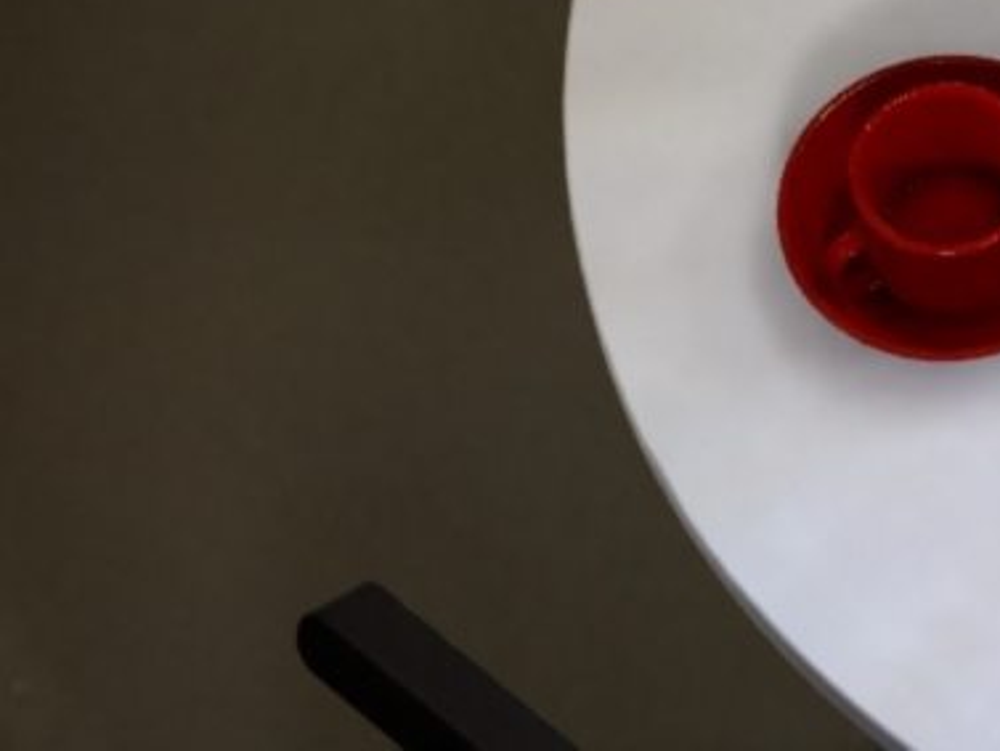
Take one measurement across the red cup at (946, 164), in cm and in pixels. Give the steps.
Real size: about 11.2 cm
Edges: (919, 310), (962, 85)
Apparent size = sqrt((962 - 919)^2 + (310 - 85)^2) = 229 px
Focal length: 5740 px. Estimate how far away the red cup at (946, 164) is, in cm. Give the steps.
Depth = focal length * real size / apparent size = 5740 * 11.2 / 229 = 280.7 cm
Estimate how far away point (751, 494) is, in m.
2.731
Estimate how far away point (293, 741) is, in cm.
349.1
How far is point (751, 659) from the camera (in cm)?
349.2
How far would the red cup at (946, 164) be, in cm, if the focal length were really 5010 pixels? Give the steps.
Depth = focal length * real size / apparent size = 5010 * 11.2 / 229 = 245.0 cm
